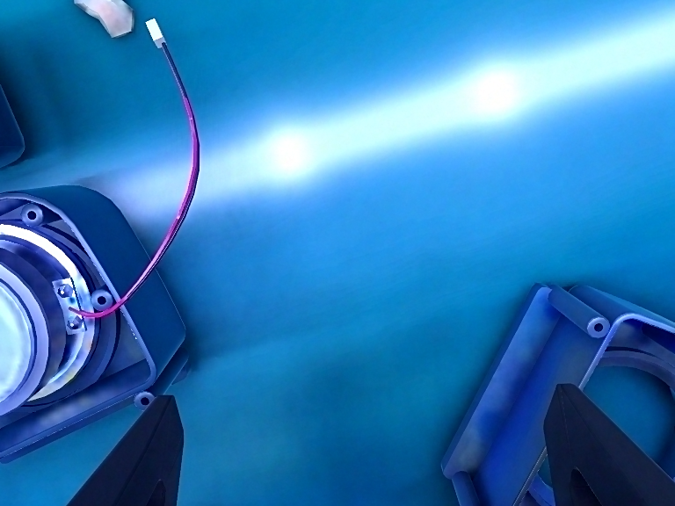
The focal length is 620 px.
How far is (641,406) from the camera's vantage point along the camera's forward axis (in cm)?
19.5

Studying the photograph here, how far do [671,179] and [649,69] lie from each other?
0.106ft

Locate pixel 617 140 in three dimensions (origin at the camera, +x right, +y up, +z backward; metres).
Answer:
(0.081, 0.032, -0.180)

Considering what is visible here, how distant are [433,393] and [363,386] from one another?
0.073 ft

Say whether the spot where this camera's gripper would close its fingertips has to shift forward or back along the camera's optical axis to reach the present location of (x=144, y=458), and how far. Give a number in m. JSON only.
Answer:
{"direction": "back", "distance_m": 0.021}

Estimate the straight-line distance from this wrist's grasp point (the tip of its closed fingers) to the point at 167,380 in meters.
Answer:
0.069

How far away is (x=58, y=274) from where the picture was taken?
168 mm

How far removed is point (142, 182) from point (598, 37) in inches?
5.39

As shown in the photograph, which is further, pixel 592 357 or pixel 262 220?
pixel 262 220

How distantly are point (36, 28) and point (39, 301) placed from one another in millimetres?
80

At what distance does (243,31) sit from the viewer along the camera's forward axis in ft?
0.574

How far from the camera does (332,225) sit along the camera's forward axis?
0.607 ft

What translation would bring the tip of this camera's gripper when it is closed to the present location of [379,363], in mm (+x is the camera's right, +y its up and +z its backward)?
(8, -4, -71)

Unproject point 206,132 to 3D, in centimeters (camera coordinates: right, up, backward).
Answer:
(-3.8, 3.5, -18.0)

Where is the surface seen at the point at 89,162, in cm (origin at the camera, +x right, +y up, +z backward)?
(-7.3, 2.6, -18.2)

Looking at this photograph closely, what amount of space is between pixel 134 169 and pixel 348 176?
6.3cm

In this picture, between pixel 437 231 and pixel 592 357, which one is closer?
pixel 592 357

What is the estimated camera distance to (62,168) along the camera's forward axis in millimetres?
182

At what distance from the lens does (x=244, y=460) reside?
0.653 ft

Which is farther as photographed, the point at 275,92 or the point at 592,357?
the point at 275,92

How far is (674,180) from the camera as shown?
0.597ft

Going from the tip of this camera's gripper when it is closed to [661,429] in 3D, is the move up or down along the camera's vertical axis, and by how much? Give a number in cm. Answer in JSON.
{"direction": "down", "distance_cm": 2.5}

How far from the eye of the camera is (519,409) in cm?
18.2

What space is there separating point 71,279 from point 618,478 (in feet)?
0.447

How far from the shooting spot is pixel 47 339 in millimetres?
154
